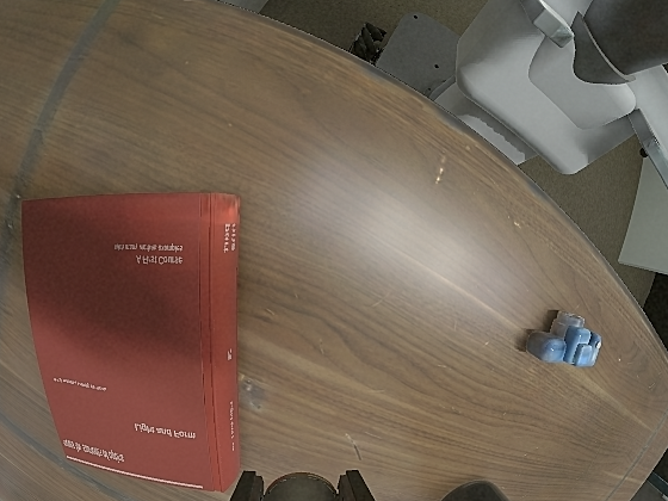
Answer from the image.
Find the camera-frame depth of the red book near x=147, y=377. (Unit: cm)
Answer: Estimated at 18.8 centimetres.
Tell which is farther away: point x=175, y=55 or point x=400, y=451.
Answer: Point x=400, y=451 is further.
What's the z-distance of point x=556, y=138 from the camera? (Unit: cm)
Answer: It's roughly 47.4 centimetres from the lens.
